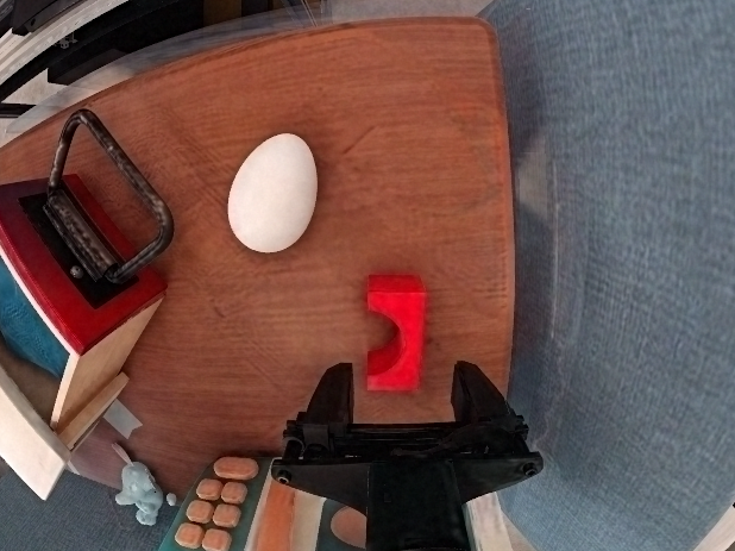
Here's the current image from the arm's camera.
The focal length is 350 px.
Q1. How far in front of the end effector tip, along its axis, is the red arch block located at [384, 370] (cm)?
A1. roughly 1.3 centimetres

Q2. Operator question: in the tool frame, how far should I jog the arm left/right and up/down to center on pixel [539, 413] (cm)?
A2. right: 14.1 centimetres, then down: 11.7 centimetres

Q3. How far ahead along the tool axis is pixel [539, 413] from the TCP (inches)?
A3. roughly 3.7 inches

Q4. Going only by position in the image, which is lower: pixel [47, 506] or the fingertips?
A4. pixel [47, 506]

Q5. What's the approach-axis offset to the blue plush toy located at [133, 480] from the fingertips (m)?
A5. roughly 0.011 metres

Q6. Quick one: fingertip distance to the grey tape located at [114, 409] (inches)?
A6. roughly 10.5 inches

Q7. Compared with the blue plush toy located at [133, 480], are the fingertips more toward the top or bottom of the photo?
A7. top

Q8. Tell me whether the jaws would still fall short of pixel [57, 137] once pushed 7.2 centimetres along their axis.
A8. no

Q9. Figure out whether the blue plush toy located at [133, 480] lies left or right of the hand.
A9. left

